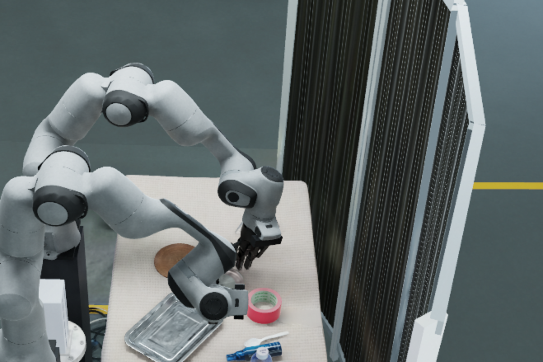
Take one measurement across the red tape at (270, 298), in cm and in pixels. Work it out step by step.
Physical size ≈ 11.1 cm
Edges: (262, 324), (265, 287)
Size in the image = √((265 − 262)² + (324 − 287)²) = 37 px
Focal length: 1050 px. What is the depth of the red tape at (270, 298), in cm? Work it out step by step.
Depth = focal length × physical size / size in the image = 1050 × 11.1 / 37 = 315.0 cm
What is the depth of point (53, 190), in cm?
231.2
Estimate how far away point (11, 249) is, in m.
2.47
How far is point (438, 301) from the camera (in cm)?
169.0
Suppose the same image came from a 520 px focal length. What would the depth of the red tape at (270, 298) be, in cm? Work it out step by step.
Depth = focal length × physical size / size in the image = 520 × 11.1 / 37 = 156.0 cm
